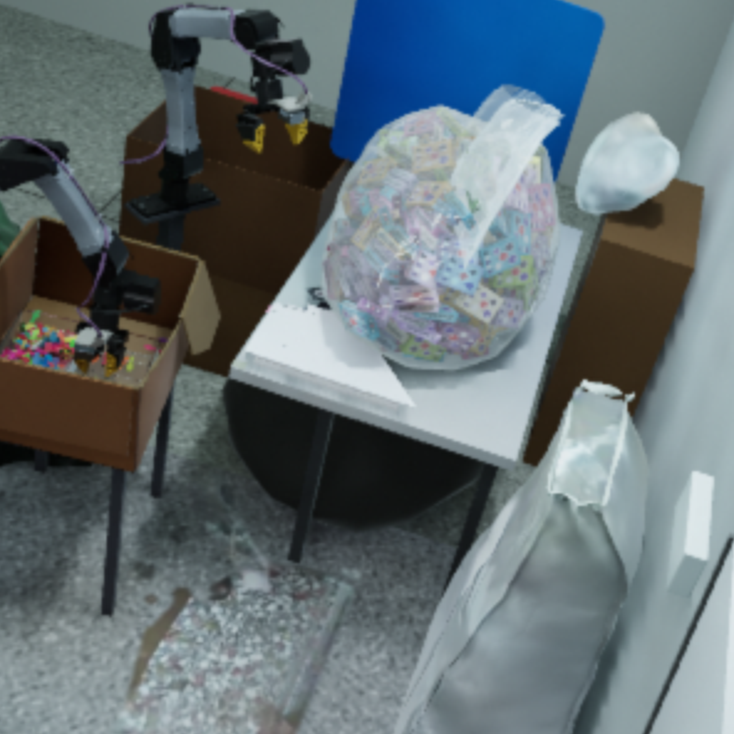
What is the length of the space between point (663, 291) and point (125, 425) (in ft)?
4.512

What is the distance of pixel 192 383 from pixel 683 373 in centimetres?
140.6

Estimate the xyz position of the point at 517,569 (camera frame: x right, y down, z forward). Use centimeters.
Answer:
(27.0, 36.3, 217.0)

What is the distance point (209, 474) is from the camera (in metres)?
3.141

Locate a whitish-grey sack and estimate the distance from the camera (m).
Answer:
(536, 668), 2.257 m

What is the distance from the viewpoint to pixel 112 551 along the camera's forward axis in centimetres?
261.8

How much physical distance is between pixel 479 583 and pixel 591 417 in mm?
393

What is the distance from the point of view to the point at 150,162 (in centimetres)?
309.7

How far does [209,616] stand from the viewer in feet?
9.167

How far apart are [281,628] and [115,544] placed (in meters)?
0.448

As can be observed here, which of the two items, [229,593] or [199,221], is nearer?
[229,593]

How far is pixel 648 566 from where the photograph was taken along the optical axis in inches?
90.19

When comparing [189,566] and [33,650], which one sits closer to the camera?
[33,650]

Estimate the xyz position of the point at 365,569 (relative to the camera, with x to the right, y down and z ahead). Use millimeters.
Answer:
(-2, 494, 2984)

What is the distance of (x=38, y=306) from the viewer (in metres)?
2.761

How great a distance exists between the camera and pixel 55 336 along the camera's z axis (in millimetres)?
2654

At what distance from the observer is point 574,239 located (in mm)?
3096
